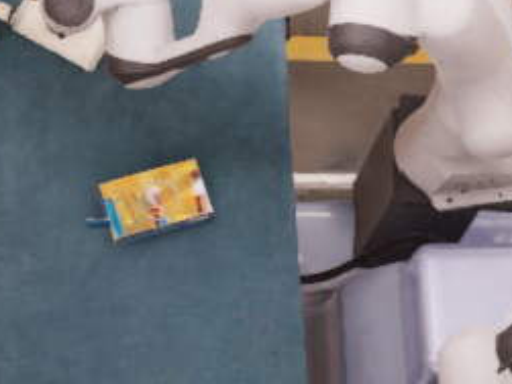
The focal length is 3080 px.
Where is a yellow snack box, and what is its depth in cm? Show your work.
Position in the image: (127, 217)
Opposite edges: (104, 215), (203, 187)
Size in the image = √((203 - 104)² + (215 - 187)²) = 103 px
Real size ≈ 15.3 cm
Depth = focal length × real size / size in the image = 3080 × 15.3 / 103 = 457.5 cm
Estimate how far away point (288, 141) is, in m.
4.58
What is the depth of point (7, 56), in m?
4.57
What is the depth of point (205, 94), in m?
4.59
